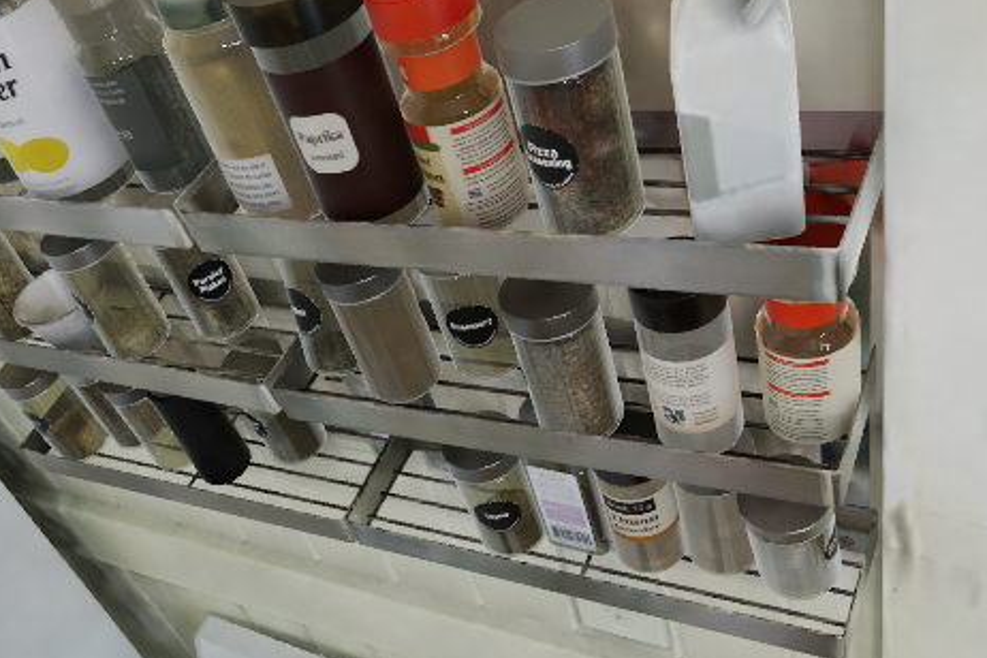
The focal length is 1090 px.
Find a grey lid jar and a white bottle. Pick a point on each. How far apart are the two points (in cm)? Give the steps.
Grey lid jar: pixel (590, 180), depth ≈ 42.1 cm
White bottle: pixel (712, 75), depth ≈ 37.0 cm
Gap in the image plane ≈ 4.2 cm
Depth gap = 42.1 − 37.0 = 5.1 cm
Total distance = √(gap in the image plane² + depth gap²) = √(4.2² + 5.1²) = 6.6 cm
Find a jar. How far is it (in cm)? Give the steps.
Pixel: (588, 381)
Opposite edges: (521, 365), (608, 346)
Size in the image = √((608 − 521)² + (365 − 346)²) = 89 px
True size ≈ 4.1 cm
Distance from the camera = focal length × true size / size in the image = 1090 × 4.1 / 89 = 50.2 cm
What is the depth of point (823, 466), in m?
0.494
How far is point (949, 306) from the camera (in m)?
0.445
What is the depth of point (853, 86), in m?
0.422
